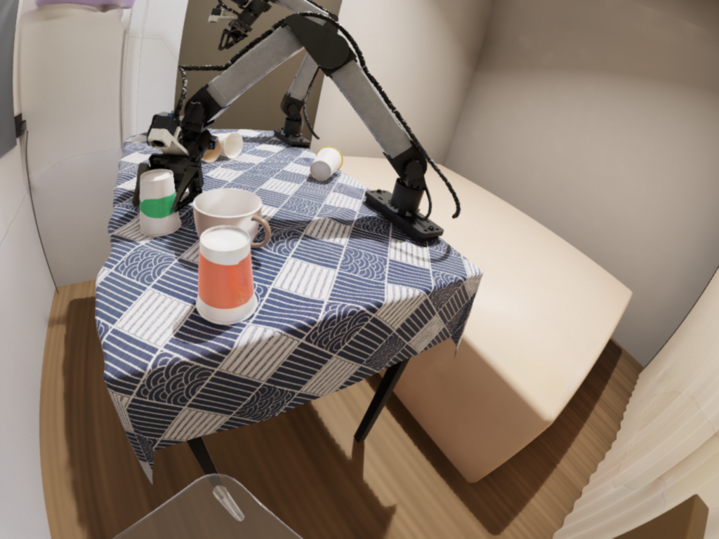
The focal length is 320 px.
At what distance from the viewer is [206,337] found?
0.305 meters

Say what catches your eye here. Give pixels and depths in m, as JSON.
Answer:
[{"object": "red paper cup", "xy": [227, 269], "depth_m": 0.302}, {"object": "white paper cup", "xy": [328, 165], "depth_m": 0.746}]

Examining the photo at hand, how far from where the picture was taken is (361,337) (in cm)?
43.4

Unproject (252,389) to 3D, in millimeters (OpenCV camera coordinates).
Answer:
(-133, 149, 359)

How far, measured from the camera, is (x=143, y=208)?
408mm

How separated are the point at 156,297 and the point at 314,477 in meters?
0.805

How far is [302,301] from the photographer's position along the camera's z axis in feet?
1.306

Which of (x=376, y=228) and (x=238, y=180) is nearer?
(x=376, y=228)

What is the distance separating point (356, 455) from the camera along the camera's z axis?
0.938 m

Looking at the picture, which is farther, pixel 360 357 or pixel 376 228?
pixel 376 228

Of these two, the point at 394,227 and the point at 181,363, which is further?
the point at 394,227

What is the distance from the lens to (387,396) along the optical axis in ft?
2.681

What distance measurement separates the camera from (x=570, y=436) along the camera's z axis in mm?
1106

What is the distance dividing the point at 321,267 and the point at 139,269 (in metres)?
0.267

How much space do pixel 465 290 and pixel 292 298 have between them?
33.2cm

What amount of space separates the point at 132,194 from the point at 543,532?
1590 mm

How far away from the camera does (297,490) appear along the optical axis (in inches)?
31.07

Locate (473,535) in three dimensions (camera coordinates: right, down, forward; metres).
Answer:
(0.371, 0.867, 0.729)
